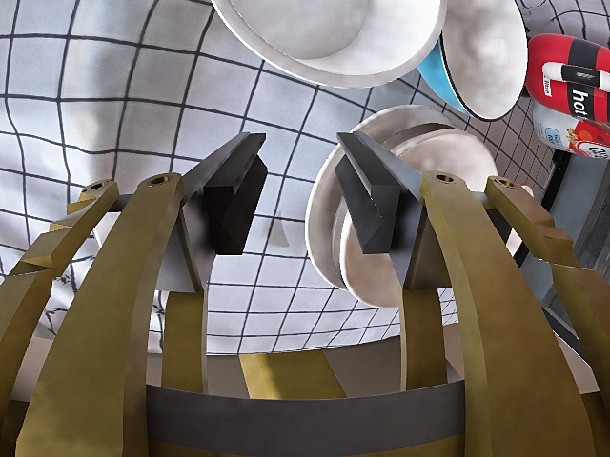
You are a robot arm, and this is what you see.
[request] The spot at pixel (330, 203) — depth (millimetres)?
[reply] 245 millimetres
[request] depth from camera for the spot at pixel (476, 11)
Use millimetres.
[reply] 172 millimetres
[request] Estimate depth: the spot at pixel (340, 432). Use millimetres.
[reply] 17 millimetres
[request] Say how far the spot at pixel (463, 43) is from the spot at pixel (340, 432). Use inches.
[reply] 13 inches
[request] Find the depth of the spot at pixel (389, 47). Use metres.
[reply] 0.15 metres
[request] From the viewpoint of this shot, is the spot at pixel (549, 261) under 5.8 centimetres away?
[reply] yes
